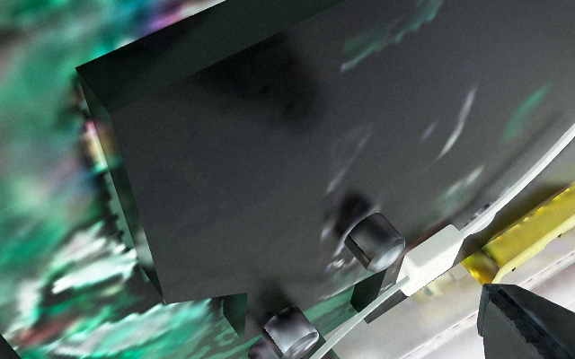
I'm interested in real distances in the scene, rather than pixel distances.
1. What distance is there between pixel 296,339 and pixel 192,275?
about 25 millimetres
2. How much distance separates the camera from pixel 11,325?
about 63 millimetres
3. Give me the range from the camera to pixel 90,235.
about 61 millimetres
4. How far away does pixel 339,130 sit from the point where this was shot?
about 65 millimetres
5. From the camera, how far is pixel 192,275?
about 67 millimetres
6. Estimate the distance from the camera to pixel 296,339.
about 87 millimetres
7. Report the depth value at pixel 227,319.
about 91 millimetres
